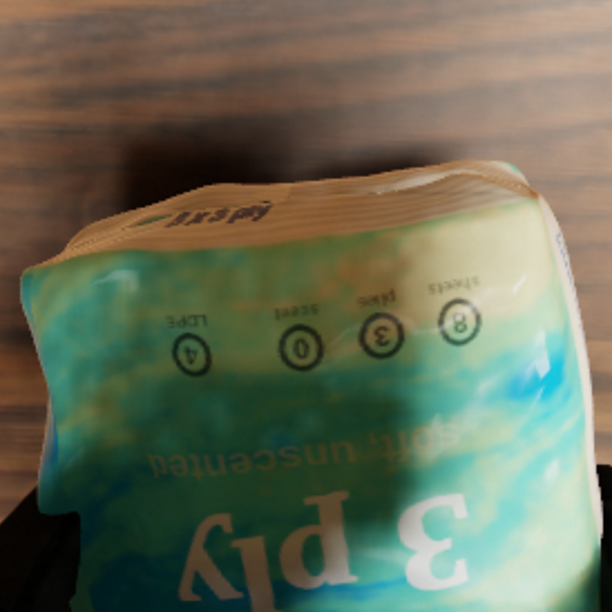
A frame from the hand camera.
Input: How far does the spot at (264,36) lie from the point of view of this shot? (Unit: mm) Number only.
Output: 126
Input: How far does the spot at (590,316) lie from the point of view of this shot? (Unit: mm) Number only.
Output: 136
Input: How far does the spot at (70,414) lie from the point of view of this shot? (Unit: mm) Number only.
Output: 95
Input: How far does the spot at (244,519) lie from the point of view of this shot? (Unit: mm) Number only.
Output: 93
Input: How far does the spot at (546,307) lie from the point of view of this shot? (Unit: mm) Number only.
Output: 86
